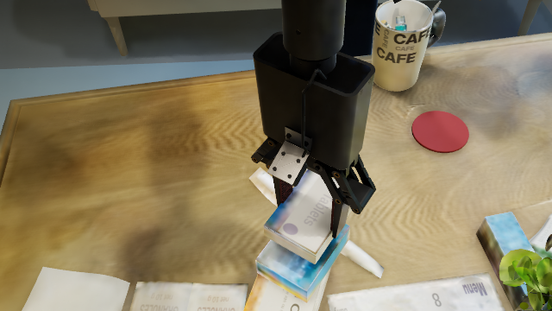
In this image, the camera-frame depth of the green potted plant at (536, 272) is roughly 48 centimeters.
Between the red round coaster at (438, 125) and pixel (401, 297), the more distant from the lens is the red round coaster at (438, 125).
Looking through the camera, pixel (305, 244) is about 55 centimeters away.
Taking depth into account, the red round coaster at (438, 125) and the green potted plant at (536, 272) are 38 centimeters apart.
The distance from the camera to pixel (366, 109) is 43 centimeters.
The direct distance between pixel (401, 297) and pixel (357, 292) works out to 5 centimeters.
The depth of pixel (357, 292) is 66 centimeters.
